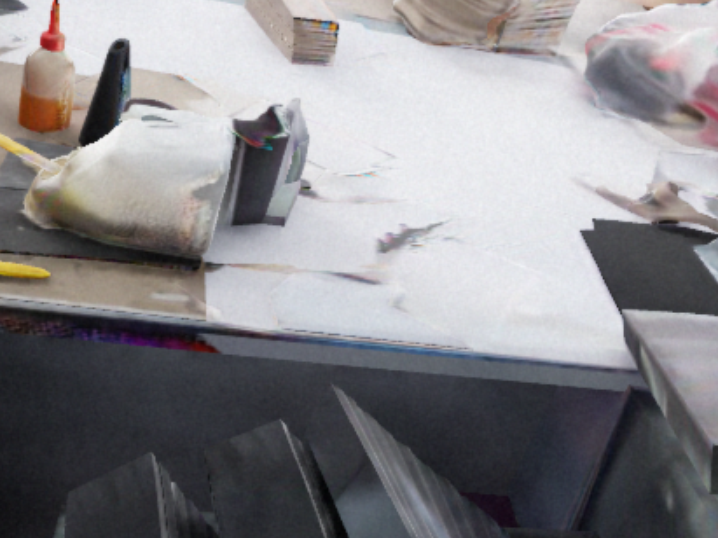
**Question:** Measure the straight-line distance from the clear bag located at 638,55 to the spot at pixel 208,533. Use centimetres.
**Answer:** 115.3

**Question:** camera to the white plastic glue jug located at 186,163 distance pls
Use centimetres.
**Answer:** 101.6

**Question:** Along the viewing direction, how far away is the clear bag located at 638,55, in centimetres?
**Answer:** 171.9

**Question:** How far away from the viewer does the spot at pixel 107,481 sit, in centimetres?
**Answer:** 83.0

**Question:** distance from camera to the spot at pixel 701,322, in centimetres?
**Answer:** 115.5

